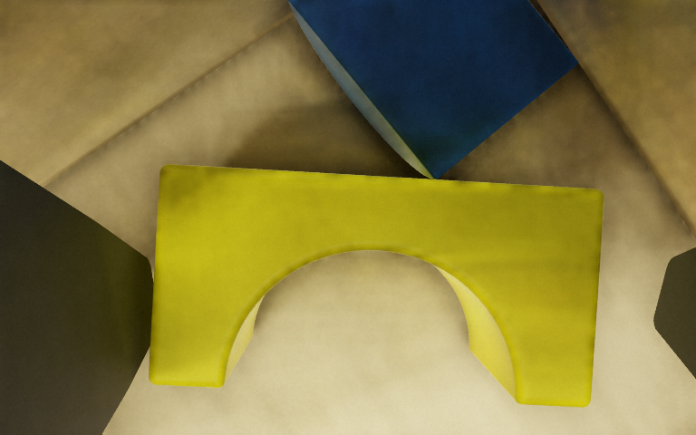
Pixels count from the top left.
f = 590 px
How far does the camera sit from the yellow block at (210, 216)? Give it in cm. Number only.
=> 7.7
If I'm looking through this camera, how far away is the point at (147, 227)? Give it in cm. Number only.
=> 10.8
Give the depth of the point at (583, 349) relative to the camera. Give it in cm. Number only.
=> 7.9
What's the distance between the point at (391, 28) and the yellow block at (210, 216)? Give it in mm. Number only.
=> 41
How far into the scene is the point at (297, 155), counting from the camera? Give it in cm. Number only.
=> 10.9
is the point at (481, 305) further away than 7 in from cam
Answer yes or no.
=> No.
